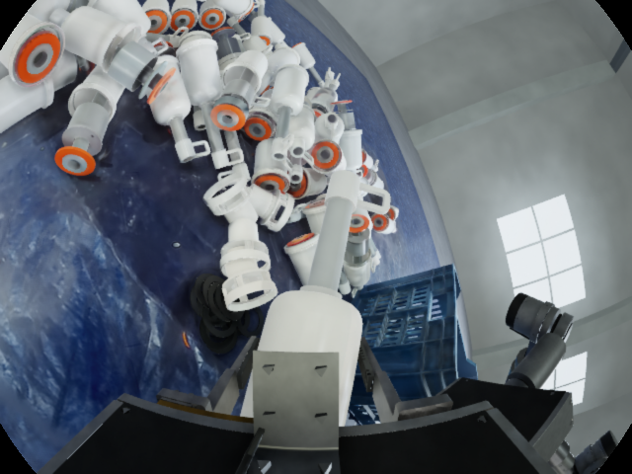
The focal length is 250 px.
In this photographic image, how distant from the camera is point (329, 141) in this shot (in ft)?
1.850

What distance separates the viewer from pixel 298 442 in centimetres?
6.1

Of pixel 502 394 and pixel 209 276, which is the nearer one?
pixel 502 394

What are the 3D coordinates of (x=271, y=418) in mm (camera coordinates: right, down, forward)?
(-14, 55, 63)

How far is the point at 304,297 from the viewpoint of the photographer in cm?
15.8

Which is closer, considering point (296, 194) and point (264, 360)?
point (264, 360)

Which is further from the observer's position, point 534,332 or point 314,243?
point 314,243

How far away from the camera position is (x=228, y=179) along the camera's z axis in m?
0.437

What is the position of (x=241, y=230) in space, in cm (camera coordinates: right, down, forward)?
(-12.2, -1.0, 40.1)

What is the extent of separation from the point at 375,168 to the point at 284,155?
0.865 meters

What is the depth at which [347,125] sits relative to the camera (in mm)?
668

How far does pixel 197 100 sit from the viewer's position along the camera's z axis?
373 millimetres

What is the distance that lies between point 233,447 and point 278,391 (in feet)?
0.092

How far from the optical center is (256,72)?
1.287 feet

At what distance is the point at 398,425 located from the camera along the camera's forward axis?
72 millimetres

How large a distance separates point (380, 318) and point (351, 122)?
535 mm
